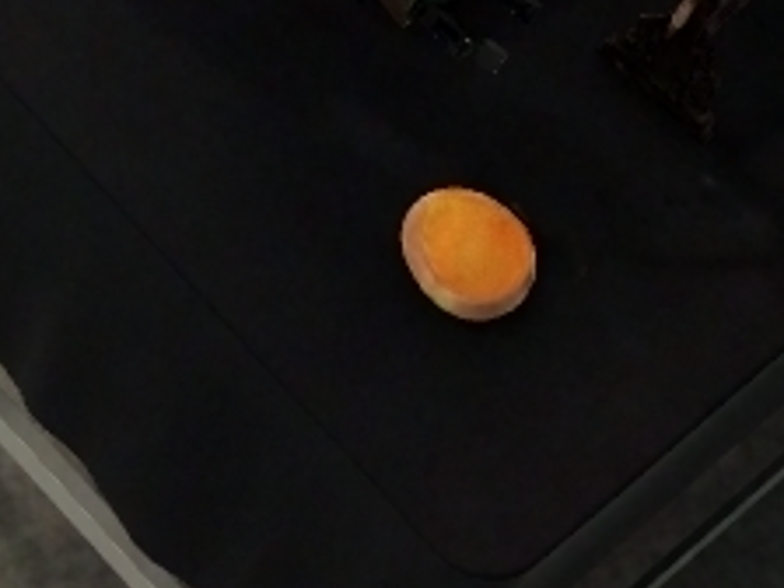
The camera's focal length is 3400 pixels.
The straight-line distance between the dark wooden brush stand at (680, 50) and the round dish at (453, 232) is 0.7 feet.
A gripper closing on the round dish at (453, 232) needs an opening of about 0.3 feet.
